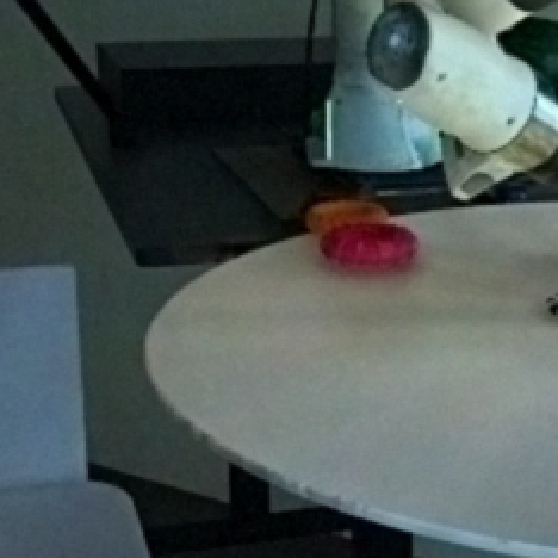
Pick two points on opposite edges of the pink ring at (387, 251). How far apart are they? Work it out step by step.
Real span ≈ 9.7 cm
Edge pixels: (319, 244), (419, 244)
Apparent span = 419 − 319 = 100 px
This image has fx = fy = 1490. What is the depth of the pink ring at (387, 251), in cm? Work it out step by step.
Distance = focal length × real span ÷ apparent span = 1490 × 9.7 ÷ 100 = 144.5 cm
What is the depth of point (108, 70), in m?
2.558
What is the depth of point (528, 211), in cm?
167.8
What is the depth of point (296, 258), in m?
1.478
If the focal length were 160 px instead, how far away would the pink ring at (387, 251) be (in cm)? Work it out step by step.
Distance = focal length × real span ÷ apparent span = 160 × 9.7 ÷ 100 = 15.5 cm
